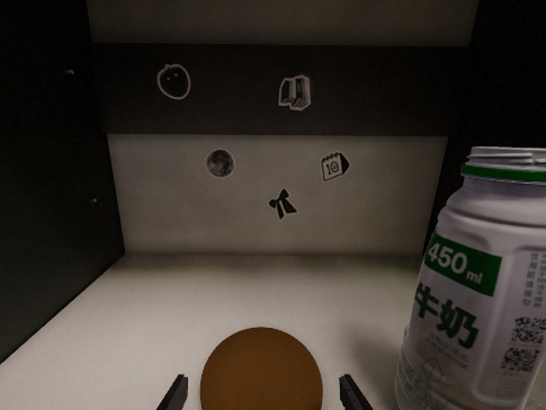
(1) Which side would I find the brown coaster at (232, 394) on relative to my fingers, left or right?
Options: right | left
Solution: left
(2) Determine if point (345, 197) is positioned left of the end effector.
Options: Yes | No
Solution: No
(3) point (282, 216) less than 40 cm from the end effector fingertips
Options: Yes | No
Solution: Yes
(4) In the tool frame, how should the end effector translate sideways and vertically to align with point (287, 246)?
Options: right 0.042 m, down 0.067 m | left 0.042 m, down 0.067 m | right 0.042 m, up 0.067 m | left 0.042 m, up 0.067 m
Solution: right 0.042 m, up 0.067 m
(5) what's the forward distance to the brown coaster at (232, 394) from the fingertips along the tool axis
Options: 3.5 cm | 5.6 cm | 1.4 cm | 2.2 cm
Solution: 3.5 cm
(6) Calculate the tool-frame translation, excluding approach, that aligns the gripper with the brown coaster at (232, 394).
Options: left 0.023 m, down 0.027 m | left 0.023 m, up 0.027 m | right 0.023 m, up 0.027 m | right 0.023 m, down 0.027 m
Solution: left 0.023 m, down 0.027 m
